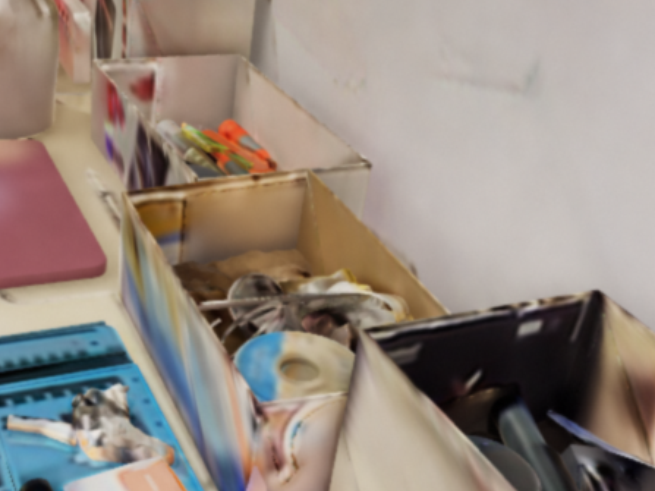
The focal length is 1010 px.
| estimated depth of the pinkish-mauve phone at (x=40, y=235) | 51.5 cm |
| distant one of the surface at (x=73, y=28), the surface at (x=384, y=290) | the surface at (x=73, y=28) |
| which nearer the surface at (x=49, y=455) or the surface at (x=6, y=115) | the surface at (x=49, y=455) |
| the surface at (x=567, y=321) camera distance | 37.1 cm |
| camera depth of the surface at (x=265, y=403) | 33.5 cm |
| range the pinkish-mauve phone at (x=40, y=235) to the surface at (x=302, y=421) | 22.9 cm |
| measured depth of the surface at (x=302, y=421) | 34.5 cm |
